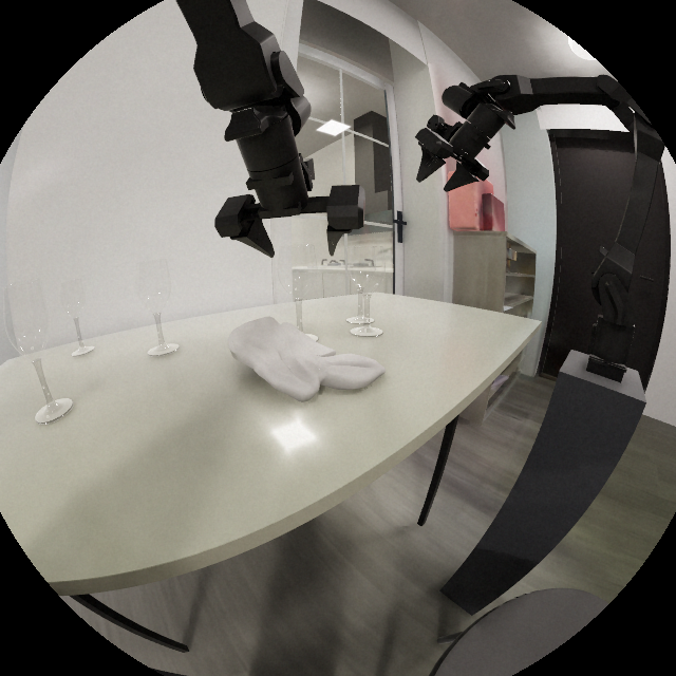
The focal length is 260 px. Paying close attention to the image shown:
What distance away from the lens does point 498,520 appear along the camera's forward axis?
1.113 ft

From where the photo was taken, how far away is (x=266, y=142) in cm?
18.4

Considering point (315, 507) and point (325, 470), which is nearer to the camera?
point (315, 507)

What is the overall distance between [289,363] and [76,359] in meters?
0.41

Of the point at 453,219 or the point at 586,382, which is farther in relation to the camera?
the point at 453,219

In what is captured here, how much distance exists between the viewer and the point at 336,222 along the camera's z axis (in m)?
0.27

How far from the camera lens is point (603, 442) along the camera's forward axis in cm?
19.5

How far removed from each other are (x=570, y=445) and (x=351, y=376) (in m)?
0.33

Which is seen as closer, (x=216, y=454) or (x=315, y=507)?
(x=315, y=507)

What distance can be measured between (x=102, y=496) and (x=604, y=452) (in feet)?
1.67

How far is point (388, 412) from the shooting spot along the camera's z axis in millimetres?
203

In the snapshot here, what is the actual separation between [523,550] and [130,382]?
68.3 centimetres

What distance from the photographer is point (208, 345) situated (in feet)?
1.21

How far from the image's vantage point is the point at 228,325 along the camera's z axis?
48.7cm

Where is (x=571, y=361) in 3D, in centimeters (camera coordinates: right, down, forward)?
(34.9, 3.5, 28.0)

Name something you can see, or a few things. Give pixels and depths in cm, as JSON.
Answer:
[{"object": "clear wine glass", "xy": [300, 274], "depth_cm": 33.4}, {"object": "white cloth", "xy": [292, 352], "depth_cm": 26.8}]

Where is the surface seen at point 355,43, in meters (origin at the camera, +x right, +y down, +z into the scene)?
(0.101, -1.713, 0.820)

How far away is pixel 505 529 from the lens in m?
0.32
